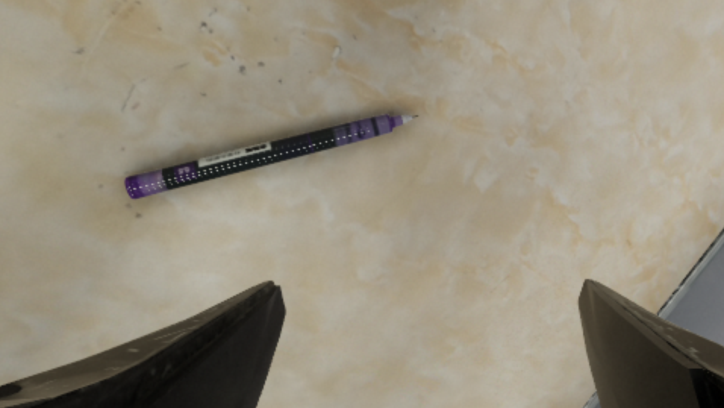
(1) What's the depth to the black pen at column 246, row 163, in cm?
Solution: about 21.8 cm
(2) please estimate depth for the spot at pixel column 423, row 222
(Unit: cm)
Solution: about 26.0 cm
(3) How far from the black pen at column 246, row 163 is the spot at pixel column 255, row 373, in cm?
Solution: about 10.5 cm
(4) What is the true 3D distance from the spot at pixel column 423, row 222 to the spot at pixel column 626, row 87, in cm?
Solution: about 14.5 cm
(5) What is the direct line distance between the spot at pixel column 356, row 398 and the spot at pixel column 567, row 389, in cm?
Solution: about 16.3 cm
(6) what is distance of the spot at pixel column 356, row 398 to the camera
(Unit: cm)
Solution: about 29.9 cm
